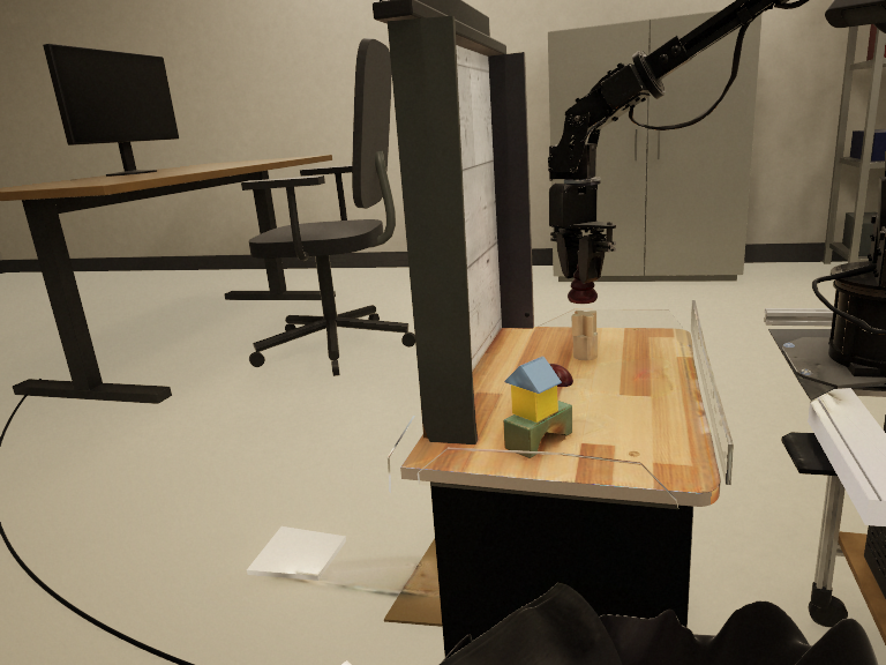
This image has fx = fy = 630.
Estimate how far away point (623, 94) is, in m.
0.606
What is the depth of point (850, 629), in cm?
36.3
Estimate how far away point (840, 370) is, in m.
0.596
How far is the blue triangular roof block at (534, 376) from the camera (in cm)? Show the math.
Actual size ≈ 3.6 cm
Opposite edges: (515, 386), (552, 368)
Apparent size = √((552 − 515)² + (386 − 368)²) = 41 px
Distance = focal length × actual size / apparent size = 630 × 3.6 / 41 = 55.3 cm
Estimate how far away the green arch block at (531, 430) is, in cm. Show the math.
Actual size ≈ 6.6 cm
Opposite edges: (504, 439), (572, 418)
Apparent size = √((572 − 504)² + (439 − 418)²) = 71 px
Distance = focal length × actual size / apparent size = 630 × 6.6 / 71 = 58.6 cm
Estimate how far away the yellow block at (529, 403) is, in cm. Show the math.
Actual size ≈ 4.0 cm
Opposite edges: (512, 403), (558, 404)
Apparent size = √((558 − 512)² + (404 − 403)²) = 46 px
Distance = focal length × actual size / apparent size = 630 × 4.0 / 46 = 54.8 cm
